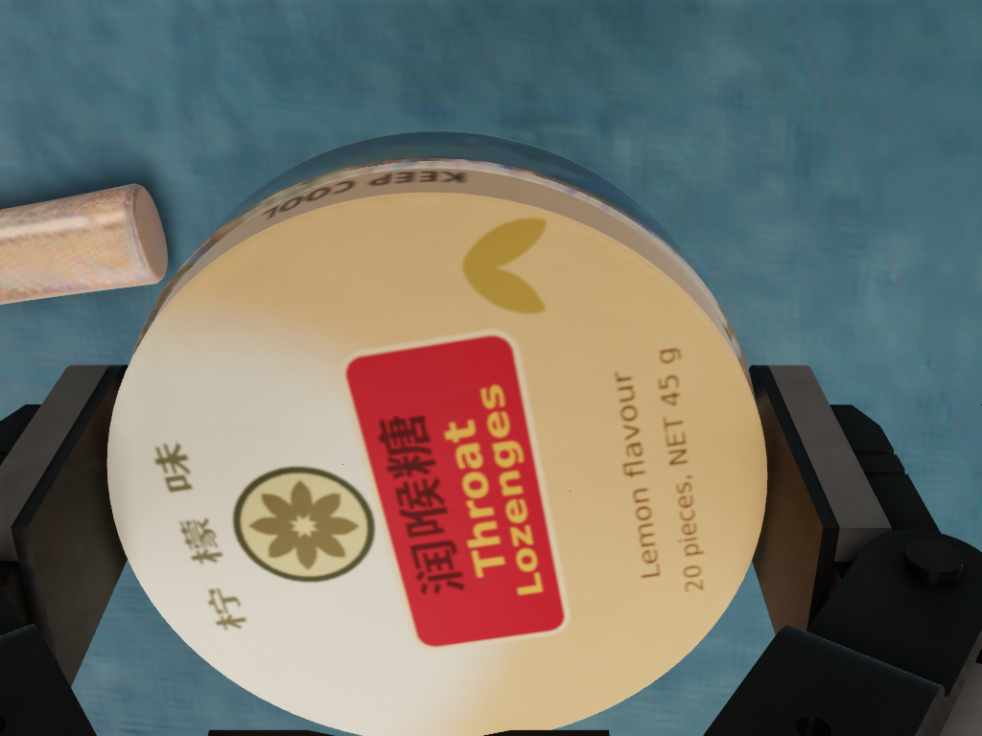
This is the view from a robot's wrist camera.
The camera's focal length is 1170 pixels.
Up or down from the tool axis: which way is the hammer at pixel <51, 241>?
down
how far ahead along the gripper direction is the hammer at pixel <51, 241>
155 millimeters
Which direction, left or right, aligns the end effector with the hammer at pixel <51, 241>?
left
